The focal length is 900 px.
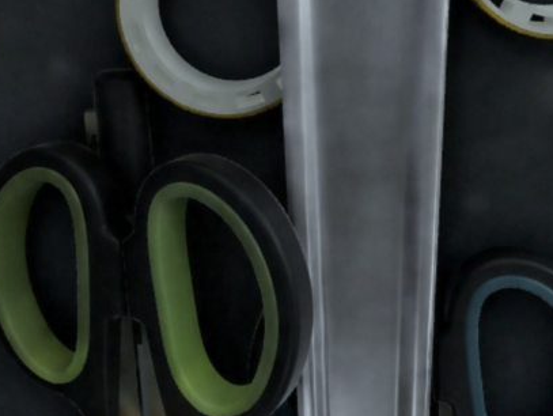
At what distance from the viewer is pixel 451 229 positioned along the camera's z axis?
169mm

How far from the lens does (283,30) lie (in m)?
0.140

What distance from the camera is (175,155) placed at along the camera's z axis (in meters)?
0.170

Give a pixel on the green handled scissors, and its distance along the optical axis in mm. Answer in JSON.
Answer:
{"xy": [108, 302], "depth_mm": 160}

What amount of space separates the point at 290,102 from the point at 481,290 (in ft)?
0.166

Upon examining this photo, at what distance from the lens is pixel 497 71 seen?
160 millimetres

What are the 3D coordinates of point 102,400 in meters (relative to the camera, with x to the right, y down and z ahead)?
(-0.032, 0.036, 0.168)

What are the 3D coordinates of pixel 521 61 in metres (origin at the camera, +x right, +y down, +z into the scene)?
(0.043, -0.026, 0.159)

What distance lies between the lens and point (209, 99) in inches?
6.28

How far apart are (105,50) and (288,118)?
4.2 cm

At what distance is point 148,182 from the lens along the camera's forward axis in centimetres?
14.9

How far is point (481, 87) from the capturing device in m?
0.161

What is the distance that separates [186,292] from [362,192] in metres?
0.036

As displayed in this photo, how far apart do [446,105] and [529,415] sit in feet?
0.216

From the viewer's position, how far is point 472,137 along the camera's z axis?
0.536 feet
